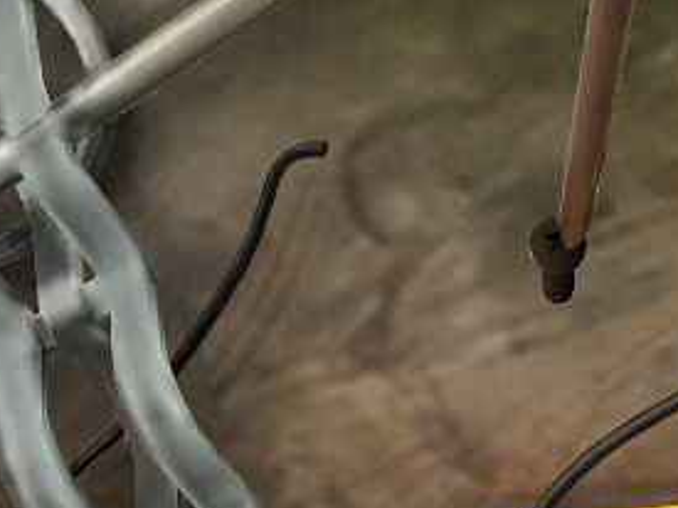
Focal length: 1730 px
- depth to the point at (245, 353): 7.9 in.
- line length the green screwdriver seen at (597, 90) to the point at (65, 393): 4.0 in.
- viewer distance to the green screwdriver seen at (597, 90): 5.0 in.
- nearest to cam (the point at (590, 139)|the point at (65, 393)): The point at (590, 139).
